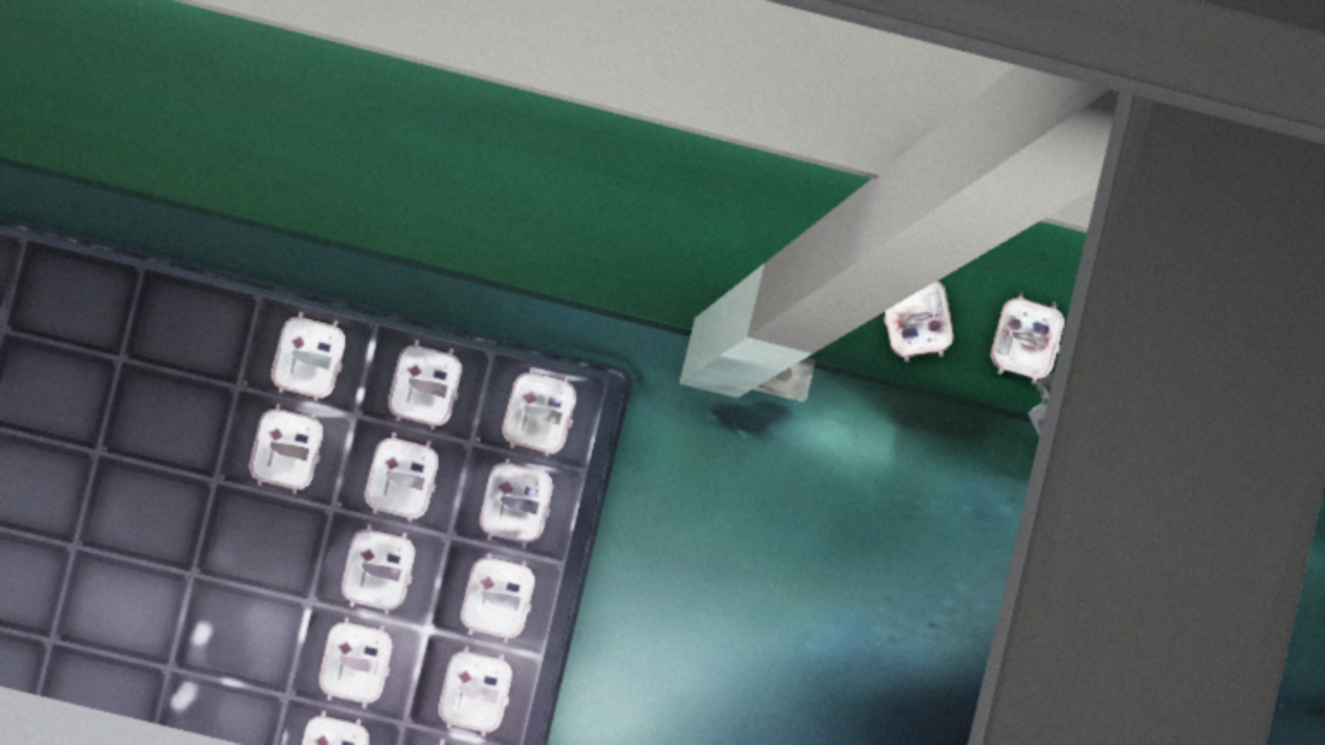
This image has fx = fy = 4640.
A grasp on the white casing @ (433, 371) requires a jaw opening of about four centimetres.
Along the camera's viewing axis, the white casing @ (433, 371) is two hundred eighty-seven centimetres out.
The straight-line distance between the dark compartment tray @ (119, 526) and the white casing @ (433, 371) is twenty-two centimetres.
